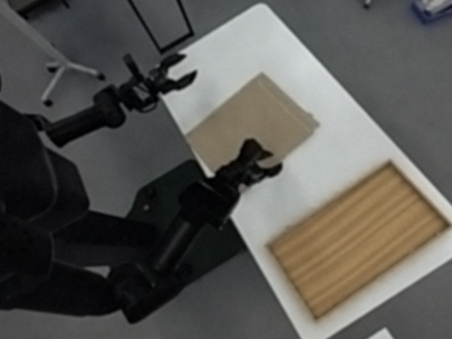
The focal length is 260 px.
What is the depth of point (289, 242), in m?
0.81
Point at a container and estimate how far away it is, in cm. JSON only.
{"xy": [437, 8], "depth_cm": 183.2}
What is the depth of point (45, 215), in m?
0.57
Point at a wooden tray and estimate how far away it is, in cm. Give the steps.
Position in the image: (376, 231)
Endpoints: (291, 282), (418, 195)
Size in pixels = √((418 - 291)² + (282 - 195)²) = 154 px
Actual size ≈ 47.4 cm
Distance from the camera = focal length · actual size / size in pixels = 260 · 47.4 / 154 = 80.0 cm
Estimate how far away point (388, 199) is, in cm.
80.4
